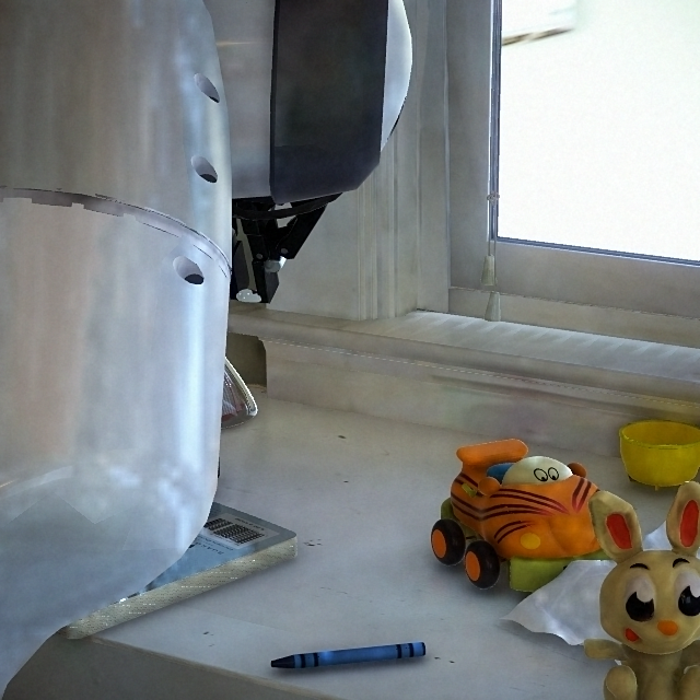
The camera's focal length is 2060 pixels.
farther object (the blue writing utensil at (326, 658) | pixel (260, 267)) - Pixel (260, 267)
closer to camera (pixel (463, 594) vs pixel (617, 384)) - Pixel (463, 594)
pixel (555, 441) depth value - 1.48 m
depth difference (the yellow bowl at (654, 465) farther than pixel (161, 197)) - 0.79 m
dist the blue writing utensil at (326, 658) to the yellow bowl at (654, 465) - 0.35 m
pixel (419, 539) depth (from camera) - 1.31 m
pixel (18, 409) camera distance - 0.55 m
